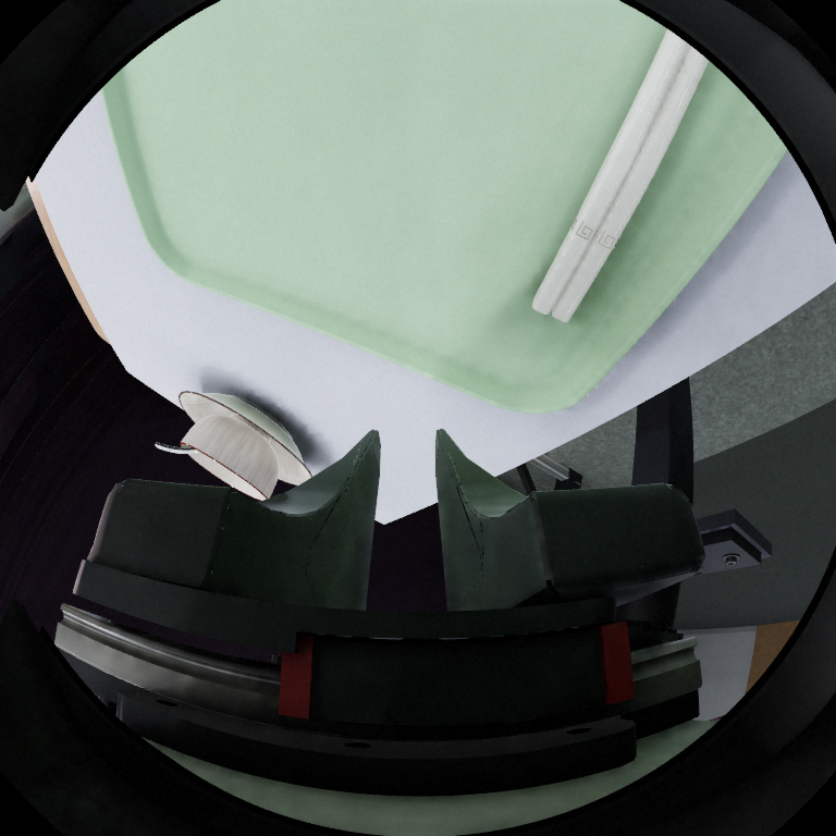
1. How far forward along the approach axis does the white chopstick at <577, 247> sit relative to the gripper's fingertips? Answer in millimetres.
24 millimetres
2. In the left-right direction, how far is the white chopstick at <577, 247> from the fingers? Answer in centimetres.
Right: 5.6 centimetres
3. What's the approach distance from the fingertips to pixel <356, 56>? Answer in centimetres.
5.4 centimetres
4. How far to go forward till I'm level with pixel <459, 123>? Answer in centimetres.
4.4 centimetres
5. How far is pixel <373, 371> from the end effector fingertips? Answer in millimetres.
95 millimetres
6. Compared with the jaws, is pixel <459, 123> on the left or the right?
Right
